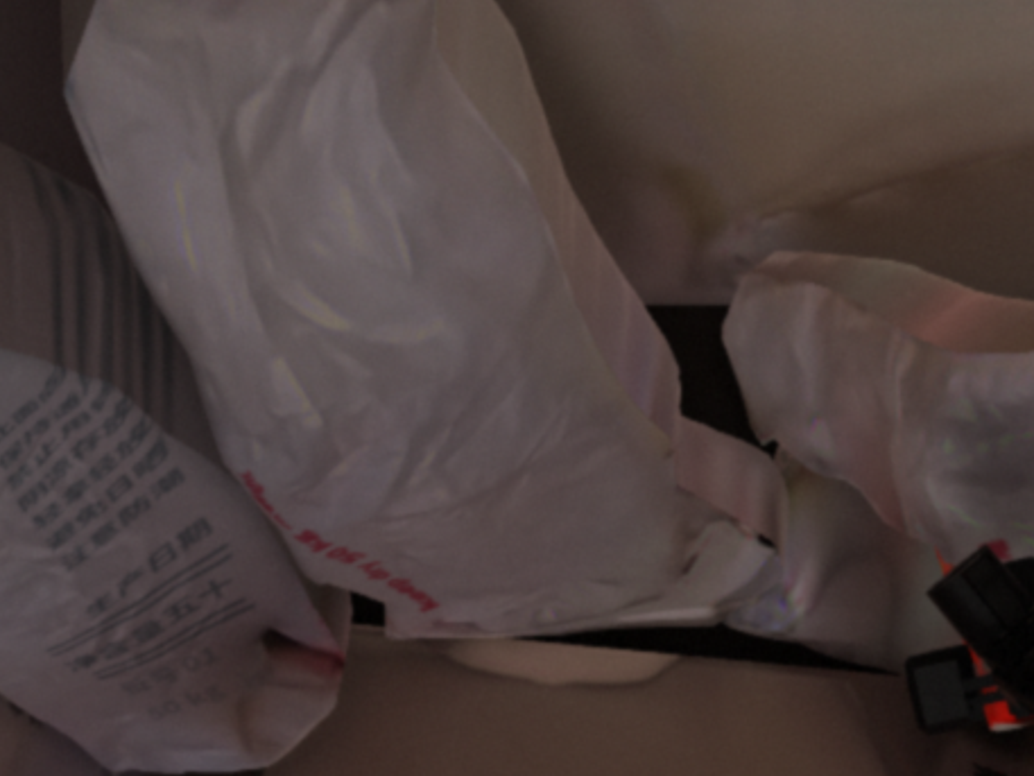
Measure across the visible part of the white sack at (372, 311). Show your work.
Real size ≈ 30.1 cm
Edge pixels: (206, 411), (572, 191)
Size in the image = √((572 - 206)² + (411 - 191)²) = 427 px
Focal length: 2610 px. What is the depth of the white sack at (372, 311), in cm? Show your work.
Distance = focal length · real size / size in the image = 2610 · 30.1 / 427 = 184.0 cm
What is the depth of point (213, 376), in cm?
172.8
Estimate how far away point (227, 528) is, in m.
1.83
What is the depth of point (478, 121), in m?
1.73
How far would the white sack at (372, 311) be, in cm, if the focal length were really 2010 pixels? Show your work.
Distance = focal length · real size / size in the image = 2010 · 30.1 / 427 = 141.7 cm
